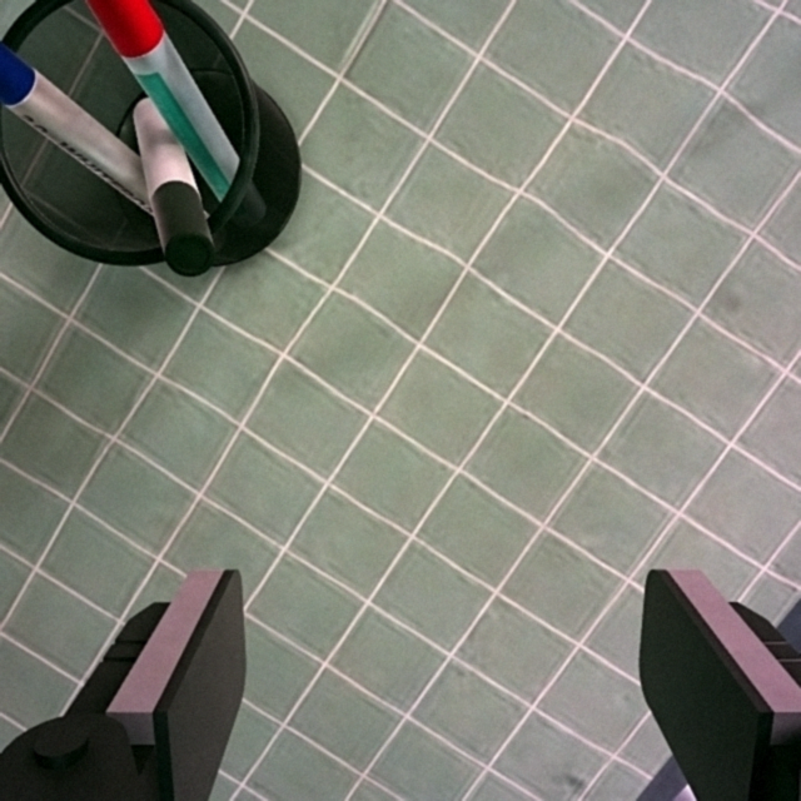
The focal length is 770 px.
how far is the hand from the white marker at (154, 153) at the finger tips
21.4 cm
how far forward along the tool axis is the marker at (185, 117) relative to the finger tips
18.0 cm
Depth estimate for pixel (148, 173), please.
26.2 cm
Homework: given the wrist camera view, must the robot's hand move up or down to point directly at the marker at (185, 117)?
up
What's the along-axis gap between the gripper tips and pixel (103, 19)?
14.6 cm
